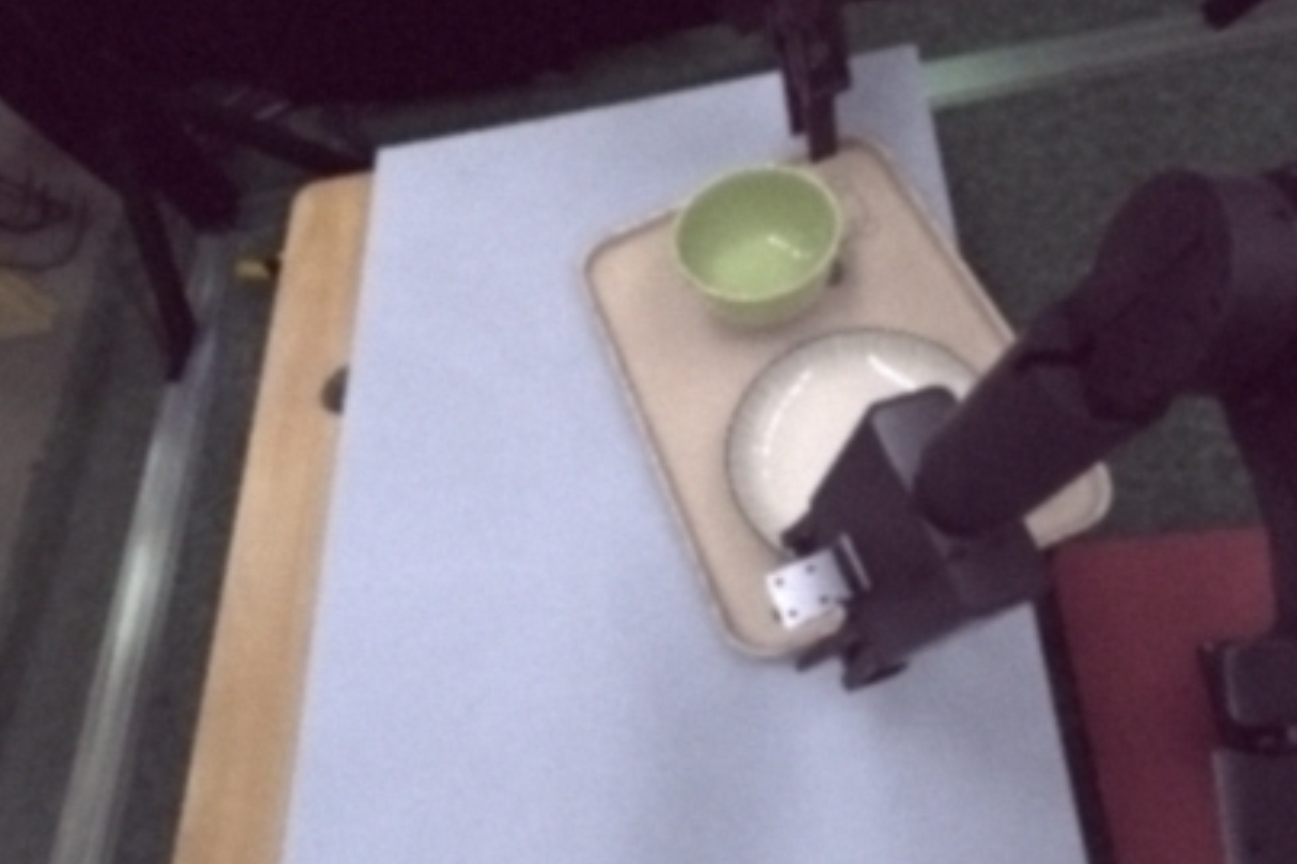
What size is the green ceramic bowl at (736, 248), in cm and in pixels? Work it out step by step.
Real size ≈ 12.6 cm
Edges: (701, 298), (819, 180)
Size in the image = √((819 - 701)² + (298 - 180)²) = 167 px
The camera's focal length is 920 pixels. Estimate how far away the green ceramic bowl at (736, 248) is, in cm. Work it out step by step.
Distance from the camera = focal length · real size / size in the image = 920 · 12.6 / 167 = 69.4 cm
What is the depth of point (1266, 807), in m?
0.210
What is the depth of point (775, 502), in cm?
63.3
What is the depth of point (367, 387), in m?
0.768
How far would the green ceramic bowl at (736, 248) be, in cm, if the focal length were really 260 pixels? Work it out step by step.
Distance from the camera = focal length · real size / size in the image = 260 · 12.6 / 167 = 19.6 cm
